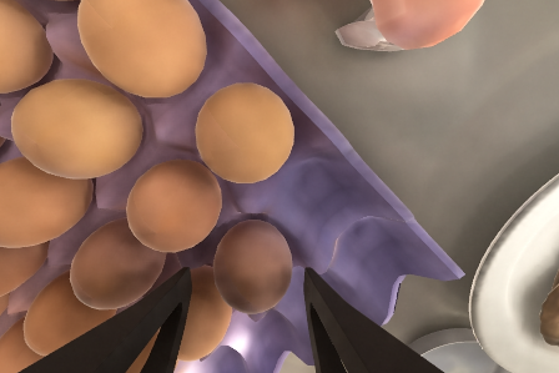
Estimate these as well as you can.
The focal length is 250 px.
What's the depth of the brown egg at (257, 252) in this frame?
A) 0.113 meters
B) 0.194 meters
A
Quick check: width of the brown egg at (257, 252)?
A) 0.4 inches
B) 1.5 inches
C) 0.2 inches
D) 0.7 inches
B
